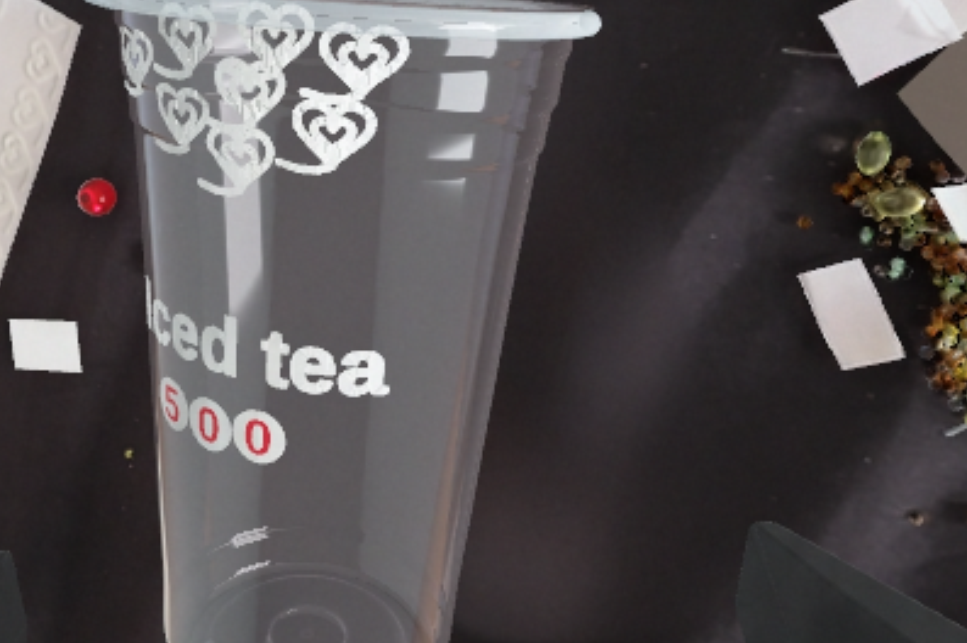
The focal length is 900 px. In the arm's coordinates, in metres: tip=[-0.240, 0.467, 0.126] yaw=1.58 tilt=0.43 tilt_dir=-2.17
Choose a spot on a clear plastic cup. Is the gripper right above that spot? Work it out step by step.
Clear plastic cup: pixel (398, 186)
Where the gripper would land: (526, 348)
Gap right in the image: about -0.008 m
Gap up in the image: about 0.045 m
Image right, in the arm's axes = (cos(yaw), sin(yaw)) = (cos(1.58), sin(1.58)) = (-0.009, 1.000)
Image up, in the arm's axes = (-sin(yaw), cos(yaw)) = (-1.000, -0.009)
Move = gap right * image right + gap up * image up = -0.008 * (-0.009, 1.000) + 0.045 * (-1.000, -0.009) = (-0.045, -0.008) m
Target = tip + move = (-0.240, 0.467) + (-0.045, -0.008) = (-0.285, 0.459) m
Distance to move = sqrt((-0.045)^2 + (-0.008)^2) = 0.046 m
Lined up (within 0.02 m)? 0.046 >= 0.02, so no
